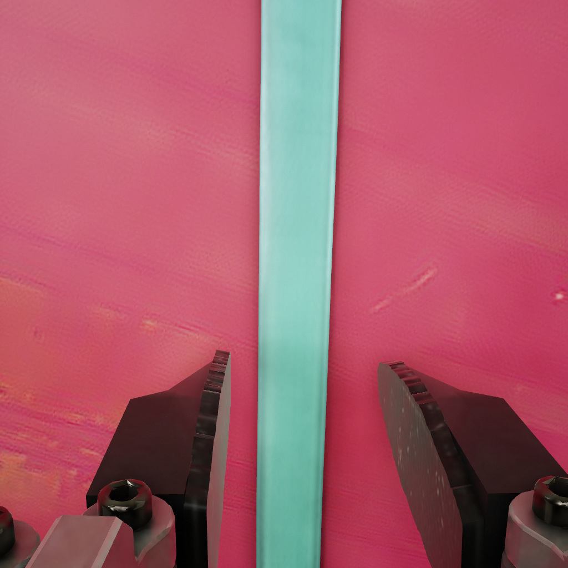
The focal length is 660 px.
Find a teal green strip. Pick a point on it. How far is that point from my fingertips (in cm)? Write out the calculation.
Where the fingertips would meet: pixel (303, 373), depth ≈ 13.5 cm
Teal green strip: pixel (293, 214), depth ≈ 14.1 cm
Forward = object depth - fingertip depth = 14.1 - 13.5 = 0.6 cm
Right of the fingertips ≈ -0.2 cm
Down from the fingertips ≈ -3.3 cm
Total distance = √(forward² + right² + down²) = √(0.6² + (-0.2)² + (-3.3)²) = 3.4 cm
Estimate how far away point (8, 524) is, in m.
0.062
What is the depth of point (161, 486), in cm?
7.6
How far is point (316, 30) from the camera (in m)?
0.132
